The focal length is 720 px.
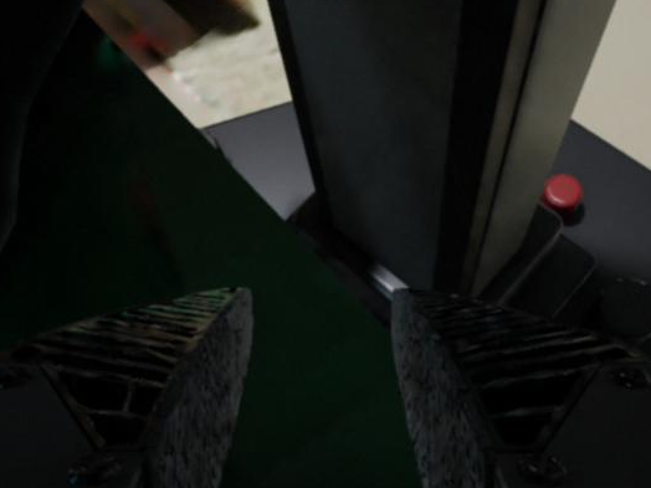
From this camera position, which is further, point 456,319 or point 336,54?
point 336,54

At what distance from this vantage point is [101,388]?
0.288 feet

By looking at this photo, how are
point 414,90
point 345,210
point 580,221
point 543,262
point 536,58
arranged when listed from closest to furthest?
1. point 536,58
2. point 414,90
3. point 345,210
4. point 543,262
5. point 580,221

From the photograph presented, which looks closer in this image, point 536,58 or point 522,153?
point 536,58

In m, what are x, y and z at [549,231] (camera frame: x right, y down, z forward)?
(0.181, -0.010, 0.580)

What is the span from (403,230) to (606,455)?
1.337 feet

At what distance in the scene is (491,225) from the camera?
425 mm

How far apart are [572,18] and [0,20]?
205 millimetres

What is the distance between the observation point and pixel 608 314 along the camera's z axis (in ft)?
1.993

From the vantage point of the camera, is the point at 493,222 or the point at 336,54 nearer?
the point at 336,54

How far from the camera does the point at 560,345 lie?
0.316 feet

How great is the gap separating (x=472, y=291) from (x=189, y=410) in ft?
1.523

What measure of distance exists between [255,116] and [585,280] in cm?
37.9

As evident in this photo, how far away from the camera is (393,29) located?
296 mm

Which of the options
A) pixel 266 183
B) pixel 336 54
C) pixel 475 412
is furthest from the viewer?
pixel 266 183

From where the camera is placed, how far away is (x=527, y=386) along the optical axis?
8.7 centimetres

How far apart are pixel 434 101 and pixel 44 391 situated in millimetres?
259

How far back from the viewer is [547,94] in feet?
1.072

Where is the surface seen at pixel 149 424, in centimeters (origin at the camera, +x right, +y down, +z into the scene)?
(-1.9, 1.9, 7.7)

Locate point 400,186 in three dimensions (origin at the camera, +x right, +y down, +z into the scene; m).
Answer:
(0.044, -0.034, 0.422)

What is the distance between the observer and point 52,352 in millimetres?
94

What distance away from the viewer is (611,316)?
0.607 metres

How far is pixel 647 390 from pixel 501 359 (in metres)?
0.018
